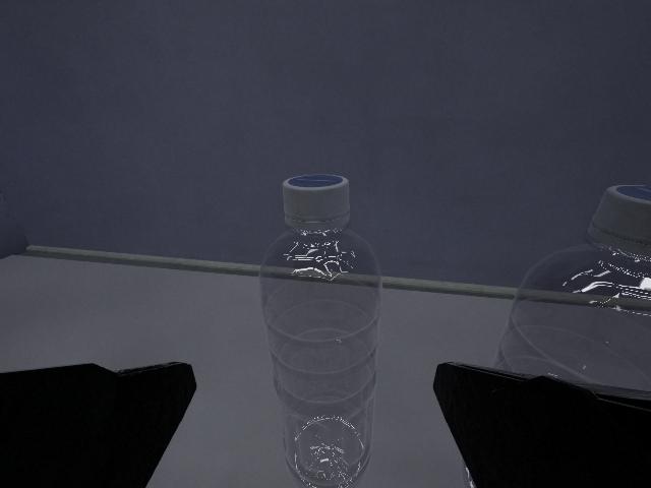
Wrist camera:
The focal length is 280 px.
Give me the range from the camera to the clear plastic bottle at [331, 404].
The clear plastic bottle at [331, 404] sits about 15 centimeters away.

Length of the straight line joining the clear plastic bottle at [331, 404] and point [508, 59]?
Around 37 centimeters.

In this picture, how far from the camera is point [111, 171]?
Maybe 46 centimeters.

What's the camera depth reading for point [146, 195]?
Its depth is about 46 centimeters.

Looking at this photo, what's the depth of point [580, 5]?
Roughly 27 centimeters from the viewpoint.

